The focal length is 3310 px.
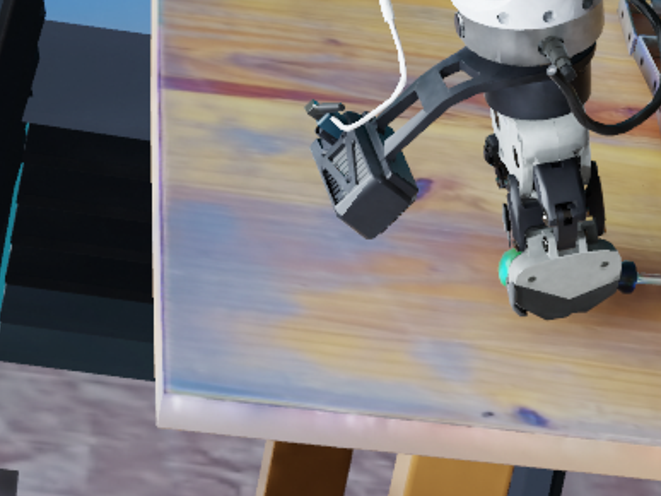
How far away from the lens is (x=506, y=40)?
168.3 centimetres

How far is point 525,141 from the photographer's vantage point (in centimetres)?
171.5

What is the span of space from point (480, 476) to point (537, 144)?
0.26m

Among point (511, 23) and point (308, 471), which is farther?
point (308, 471)

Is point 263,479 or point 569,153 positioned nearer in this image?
point 569,153

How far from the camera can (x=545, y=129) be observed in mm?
1714

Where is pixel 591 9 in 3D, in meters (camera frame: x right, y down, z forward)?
(0.133, -0.121, 1.681)

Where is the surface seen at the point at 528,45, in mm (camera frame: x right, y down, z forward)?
(101, -103, 1682)

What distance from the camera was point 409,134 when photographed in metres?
1.70

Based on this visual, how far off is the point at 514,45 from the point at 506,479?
316mm

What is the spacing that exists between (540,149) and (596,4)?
0.08 meters

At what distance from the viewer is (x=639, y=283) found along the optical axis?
5.988 ft

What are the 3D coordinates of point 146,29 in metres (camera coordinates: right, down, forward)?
(-0.142, -0.168, 2.548)

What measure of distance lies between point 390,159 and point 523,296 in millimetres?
115

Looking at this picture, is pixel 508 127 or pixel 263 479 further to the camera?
pixel 263 479

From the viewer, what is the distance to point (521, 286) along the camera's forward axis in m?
1.75

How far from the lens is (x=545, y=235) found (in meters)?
1.75

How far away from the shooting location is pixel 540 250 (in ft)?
5.75

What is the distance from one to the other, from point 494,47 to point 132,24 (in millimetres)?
883

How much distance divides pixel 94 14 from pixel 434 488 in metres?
0.74

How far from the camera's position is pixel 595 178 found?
1.75m
